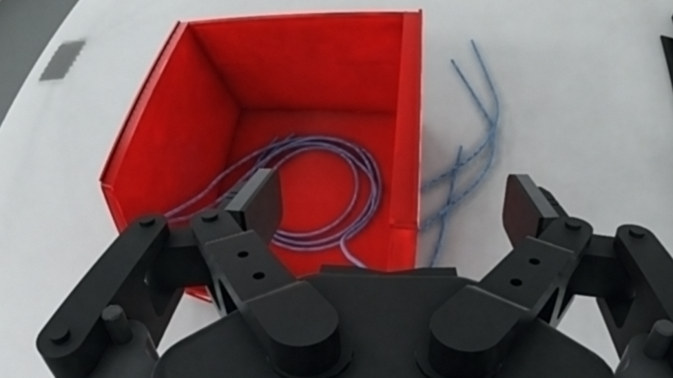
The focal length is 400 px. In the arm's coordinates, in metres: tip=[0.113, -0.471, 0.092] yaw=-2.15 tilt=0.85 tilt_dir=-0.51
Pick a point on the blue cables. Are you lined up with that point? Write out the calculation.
Blue cables: pixel (196, 199)
Where the gripper would land if lowered straight down: (402, 238)
Error right in the picture ≈ -0.178 m
Error up in the picture ≈ 0.049 m
Picture right, in the arm's axes = (cos(yaw), sin(yaw)) = (cos(-2.15), sin(-2.15)) = (-0.547, -0.837)
Picture up, in the arm's axes = (-sin(yaw), cos(yaw)) = (0.837, -0.547)
Move = error right * picture right + error up * picture up = -0.178 * (-0.547, -0.837) + 0.049 * (0.837, -0.547) = (0.138, 0.122) m
Target = tip + move = (0.113, -0.471) + (0.138, 0.122) = (0.251, -0.349) m
Distance to move = sqrt(0.138^2 + 0.122^2) = 0.184 m
Lined up (within 0.02 m)? 0.184 >= 0.02, so no
